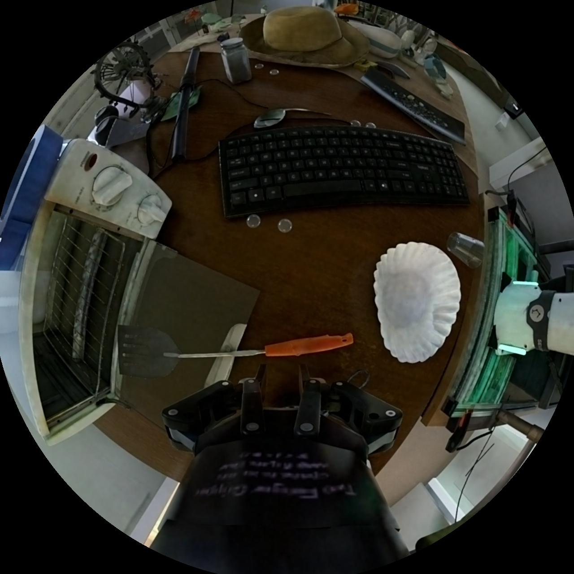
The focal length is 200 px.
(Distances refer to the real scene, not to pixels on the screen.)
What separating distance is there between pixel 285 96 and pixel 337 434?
0.47 m

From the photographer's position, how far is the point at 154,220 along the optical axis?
22.0 cm

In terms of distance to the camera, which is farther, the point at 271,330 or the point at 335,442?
the point at 271,330

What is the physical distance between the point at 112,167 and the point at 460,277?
50.0 centimetres

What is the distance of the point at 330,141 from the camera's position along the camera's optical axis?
0.24 m

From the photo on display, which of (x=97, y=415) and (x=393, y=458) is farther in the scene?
(x=393, y=458)

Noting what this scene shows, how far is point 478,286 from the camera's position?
0.32 m

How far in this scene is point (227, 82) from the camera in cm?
26.5

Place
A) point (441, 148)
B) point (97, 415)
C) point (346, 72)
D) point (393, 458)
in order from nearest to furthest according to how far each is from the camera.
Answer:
point (97, 415), point (441, 148), point (346, 72), point (393, 458)

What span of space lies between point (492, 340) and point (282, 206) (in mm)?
496

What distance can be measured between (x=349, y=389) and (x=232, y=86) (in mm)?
530

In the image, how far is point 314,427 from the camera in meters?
0.08

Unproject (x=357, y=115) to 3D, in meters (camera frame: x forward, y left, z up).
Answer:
(0.267, -0.130, 0.317)

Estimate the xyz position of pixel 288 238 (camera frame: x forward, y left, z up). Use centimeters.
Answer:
(26.5, -0.1, 6.4)

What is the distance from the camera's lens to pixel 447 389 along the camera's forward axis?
31.1 cm

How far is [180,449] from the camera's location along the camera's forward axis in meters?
0.08

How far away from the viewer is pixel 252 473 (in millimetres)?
35

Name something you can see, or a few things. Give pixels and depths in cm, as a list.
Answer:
- black keyboard [274,176]: 24.7 cm
- glass jar [236,65]: 21.3 cm
- white coffee filter [413,323]: 26.1 cm
- long dark pole [180,152]: 20.6 cm
- tan hat [298,59]: 25.4 cm
- slotted spatula [155,339]: 22.2 cm
